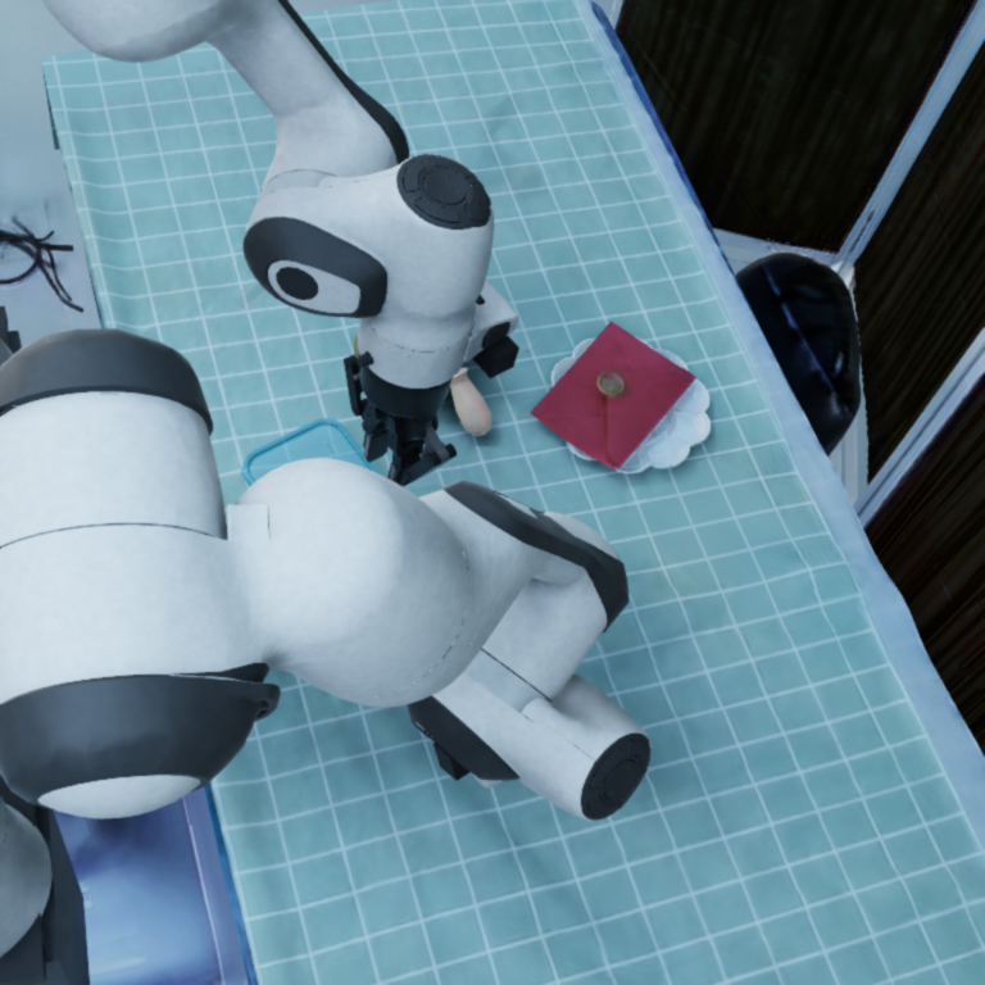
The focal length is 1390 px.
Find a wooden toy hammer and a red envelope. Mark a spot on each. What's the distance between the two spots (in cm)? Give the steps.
Wooden toy hammer: pixel (479, 420), depth ≈ 142.9 cm
Red envelope: pixel (613, 393), depth ≈ 147.8 cm
Difference in the image plane ≈ 14.6 cm
Depth difference = 147.8 - 142.9 = 4.9 cm
Distance = √(difference in the image plane² + depth difference²) = √(14.6² + 4.9²) = 15.4 cm
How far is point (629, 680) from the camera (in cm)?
133.7
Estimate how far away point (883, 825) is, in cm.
130.1
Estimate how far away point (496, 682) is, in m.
0.921
